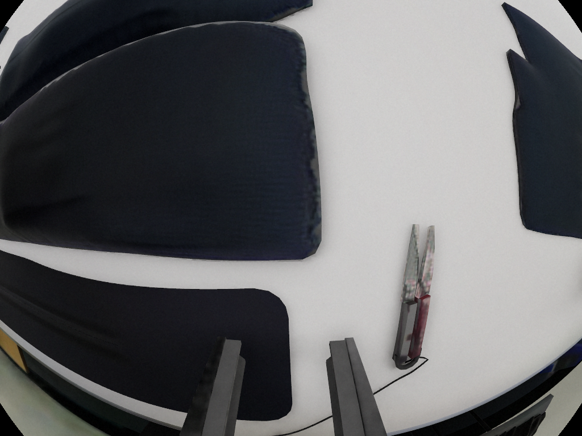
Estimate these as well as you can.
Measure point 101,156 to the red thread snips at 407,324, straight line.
Straight line: 208 mm.
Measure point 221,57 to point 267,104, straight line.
Straight line: 45 mm.
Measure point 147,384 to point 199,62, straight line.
Straight line: 235 mm.
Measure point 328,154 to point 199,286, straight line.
Straight line: 113 mm.
